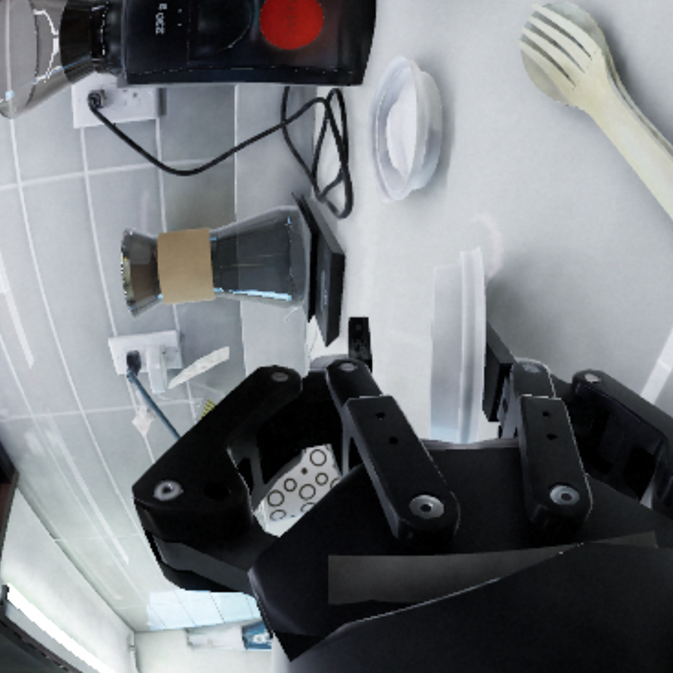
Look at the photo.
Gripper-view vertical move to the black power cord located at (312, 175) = up
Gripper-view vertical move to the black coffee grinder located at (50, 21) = up
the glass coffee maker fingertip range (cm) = 38.8
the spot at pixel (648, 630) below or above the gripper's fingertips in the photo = below
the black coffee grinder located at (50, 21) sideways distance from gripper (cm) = left: 27.7
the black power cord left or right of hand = left
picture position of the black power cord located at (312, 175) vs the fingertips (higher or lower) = higher
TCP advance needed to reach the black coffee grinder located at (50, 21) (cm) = 18.8
